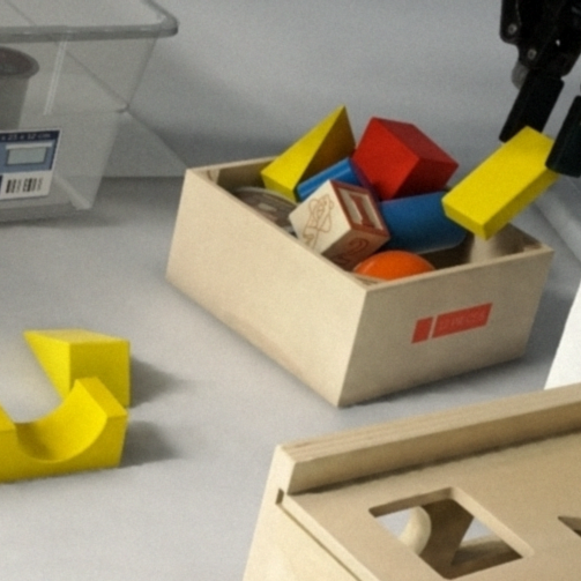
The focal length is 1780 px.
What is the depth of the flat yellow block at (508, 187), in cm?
90.5
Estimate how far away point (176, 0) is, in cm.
129.7
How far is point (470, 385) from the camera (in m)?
0.864
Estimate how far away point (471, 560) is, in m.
0.574
